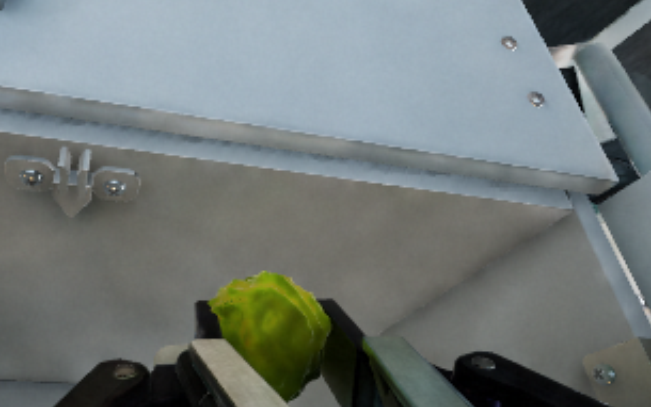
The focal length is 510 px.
Operator: Verify: the surface at <176, 280> has smaller depth from the camera than the surface at <284, 337>.
Robot: nope
Operator: Which is at a greater distance from the camera, the surface at <82, 137> or the surface at <592, 352>?
Robot: The surface at <592, 352> is more distant.
Operator: depth from camera for the surface at <152, 182>
(Unit: mm)
Robot: About 158 millimeters from the camera.
Operator: is the surface at <252, 254> closer than 100 millimeters to the camera
Robot: nope
Operator: At what distance from the camera does the surface at <590, 233> appear? (Unit: mm)
Robot: That's 210 millimeters.
Operator: In the actual world, the surface at <176, 280> is how far from the surface at <590, 233>? (Unit: mm)
Robot: I'd say 156 millimeters.
